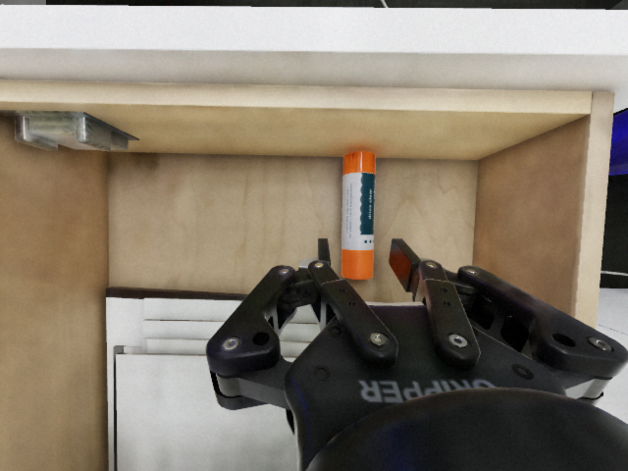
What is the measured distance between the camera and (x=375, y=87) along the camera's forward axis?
11.9 cm

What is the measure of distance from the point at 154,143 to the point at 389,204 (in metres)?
0.20

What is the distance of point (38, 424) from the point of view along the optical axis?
0.16 metres

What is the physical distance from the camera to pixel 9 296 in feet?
0.46

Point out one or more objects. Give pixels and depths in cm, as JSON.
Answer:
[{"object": "glue stick", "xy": [354, 167], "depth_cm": 17.8}]

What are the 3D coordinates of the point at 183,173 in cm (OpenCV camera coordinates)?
(-12.0, -5.7, 20.5)

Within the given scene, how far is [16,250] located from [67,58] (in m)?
0.13

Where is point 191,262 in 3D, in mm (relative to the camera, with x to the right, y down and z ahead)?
(-114, 25, 208)

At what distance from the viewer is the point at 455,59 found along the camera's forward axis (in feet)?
0.33

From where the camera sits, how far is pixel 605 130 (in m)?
0.12

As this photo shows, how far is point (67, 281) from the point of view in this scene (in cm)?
17.4

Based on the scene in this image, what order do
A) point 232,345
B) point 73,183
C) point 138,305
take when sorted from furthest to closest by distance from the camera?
1. point 138,305
2. point 73,183
3. point 232,345

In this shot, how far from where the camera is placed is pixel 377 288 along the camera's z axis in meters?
0.21

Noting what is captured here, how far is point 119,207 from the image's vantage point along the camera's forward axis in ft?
0.68

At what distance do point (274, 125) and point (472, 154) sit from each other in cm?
16.5

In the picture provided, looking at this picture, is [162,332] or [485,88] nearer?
[485,88]

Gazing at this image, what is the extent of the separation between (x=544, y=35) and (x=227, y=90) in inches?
5.82

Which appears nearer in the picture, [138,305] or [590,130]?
[590,130]
